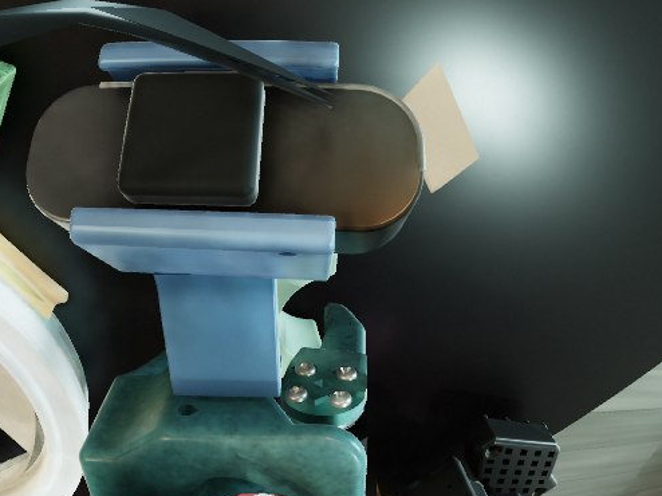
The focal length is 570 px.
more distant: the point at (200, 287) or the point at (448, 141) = The point at (448, 141).
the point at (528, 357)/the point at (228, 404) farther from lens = The point at (528, 357).
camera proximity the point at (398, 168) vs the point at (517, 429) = The point at (398, 168).
